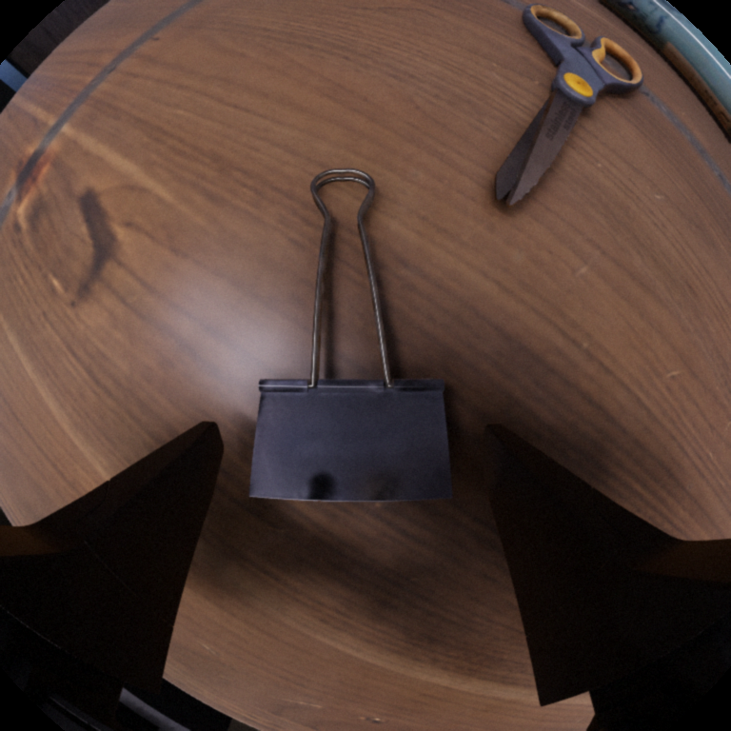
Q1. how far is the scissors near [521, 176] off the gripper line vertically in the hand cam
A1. 7.4 cm up

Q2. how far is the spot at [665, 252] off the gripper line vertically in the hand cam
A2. 5.9 cm up

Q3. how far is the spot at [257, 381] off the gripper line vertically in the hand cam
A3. 0.8 cm up

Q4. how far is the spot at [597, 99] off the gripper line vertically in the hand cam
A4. 13.9 cm up

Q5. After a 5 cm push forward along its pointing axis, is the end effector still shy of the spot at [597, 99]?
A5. Yes

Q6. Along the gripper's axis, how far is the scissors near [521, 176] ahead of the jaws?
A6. 4.2 cm

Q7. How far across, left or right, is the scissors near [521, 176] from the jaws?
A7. 5.8 cm to the right

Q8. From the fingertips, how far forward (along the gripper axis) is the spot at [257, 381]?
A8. 1.8 cm

